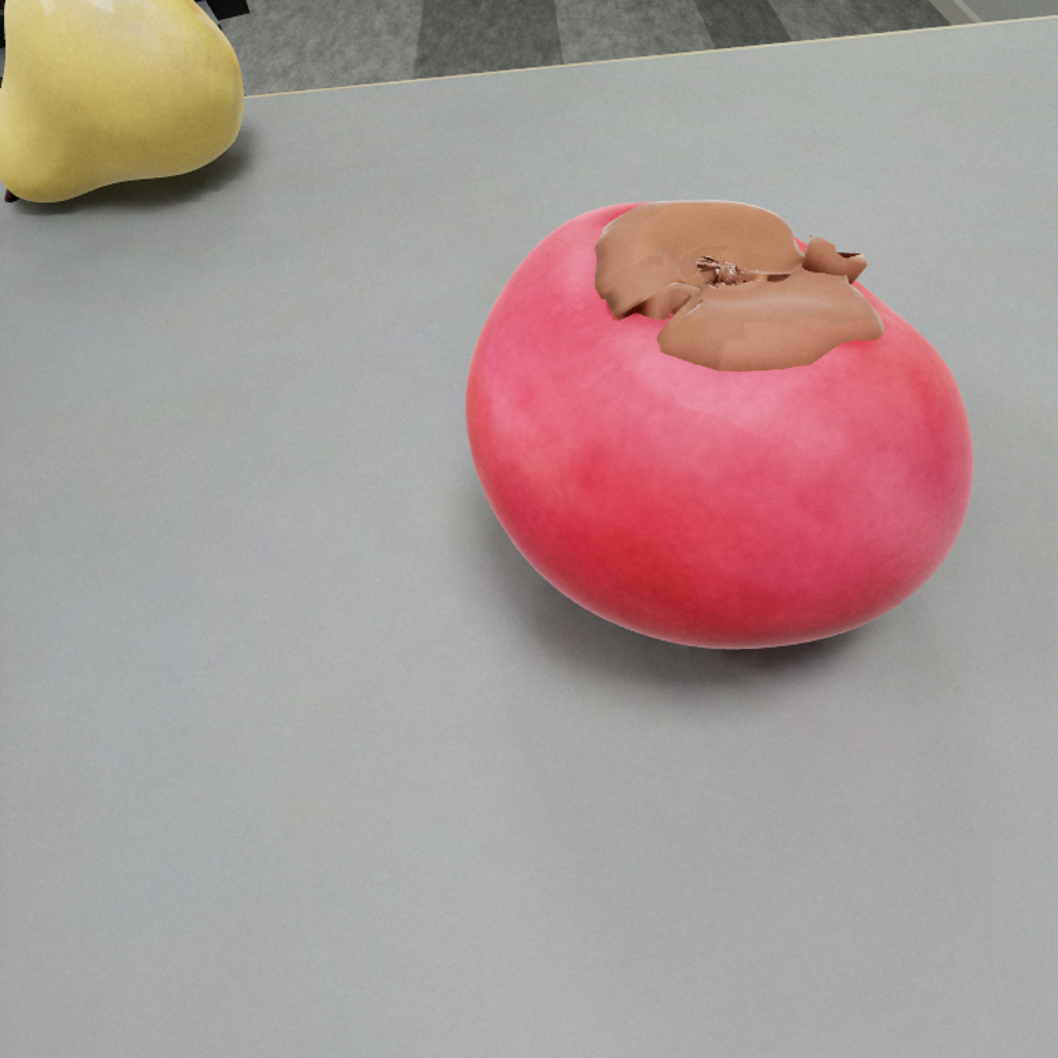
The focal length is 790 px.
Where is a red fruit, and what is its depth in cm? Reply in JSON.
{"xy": [780, 413], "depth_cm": 9.9}
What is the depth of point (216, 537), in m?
0.18
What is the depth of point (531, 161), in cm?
27.3
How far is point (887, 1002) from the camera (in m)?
0.11
